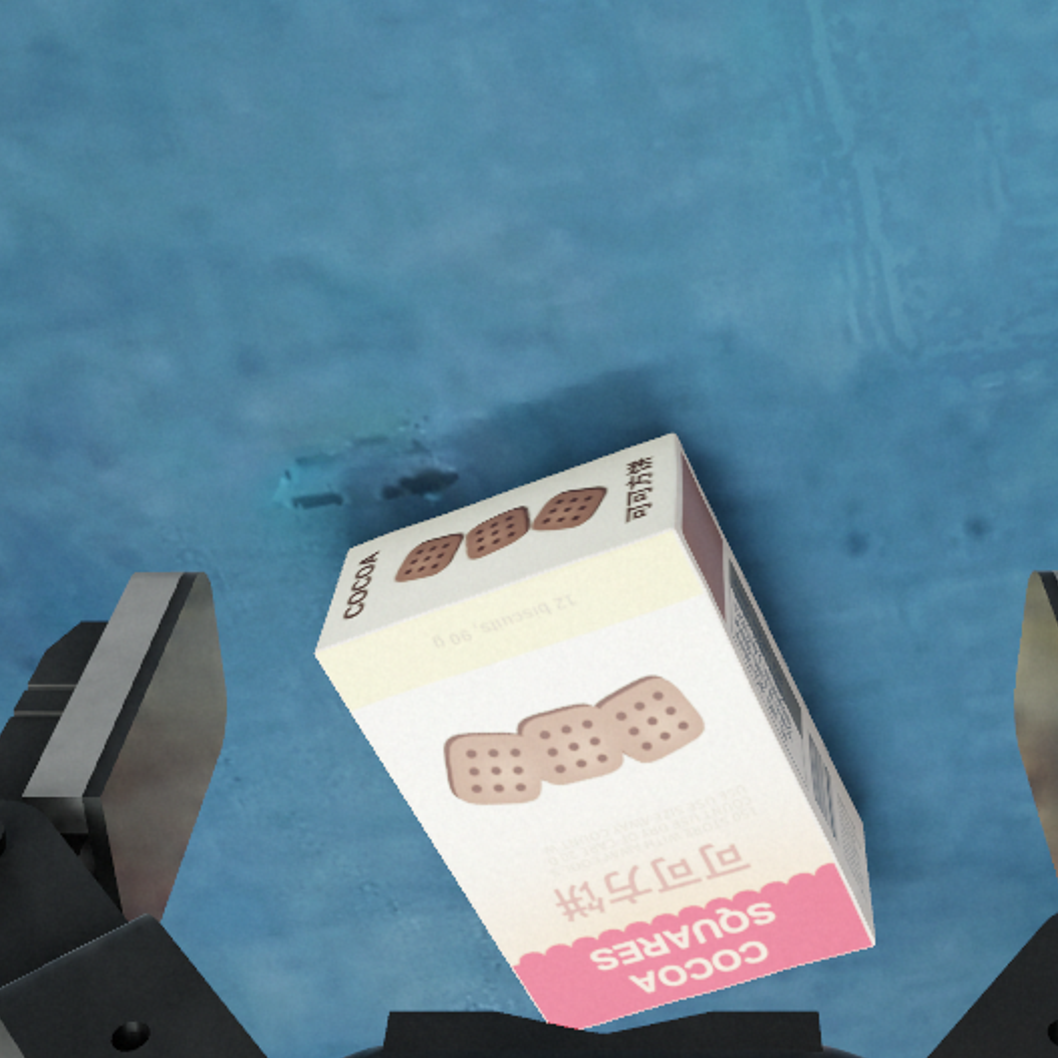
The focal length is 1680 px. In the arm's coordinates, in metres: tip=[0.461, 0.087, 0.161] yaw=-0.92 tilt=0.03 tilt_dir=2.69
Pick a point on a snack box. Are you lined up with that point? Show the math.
Snack box: pixel (518, 723)
Spot straight below the gripper: (661, 14)
Gap right in the picture ≈ -0.036 m
Gap up in the picture ≈ -0.174 m
Picture right, in the arm's axes = (cos(yaw), sin(yaw)) = (cos(-0.92), sin(-0.92)) = (0.606, -0.796)
Picture up, in the arm's axes = (-sin(yaw), cos(yaw)) = (0.796, 0.606)
Move = gap right × picture right + gap up × picture up = -0.036 × (0.606, -0.796) + (-0.174) × (0.796, 0.606) = (-0.160, -0.077) m
New position = tip + move = (0.461, 0.087) + (-0.160, -0.077) = (0.301, 0.010) m
Length of the move = √((-0.160)² + (-0.077)²) = 0.178 m
Lined up (within 0.02 m)? 0.178 ≥ 0.02, so no
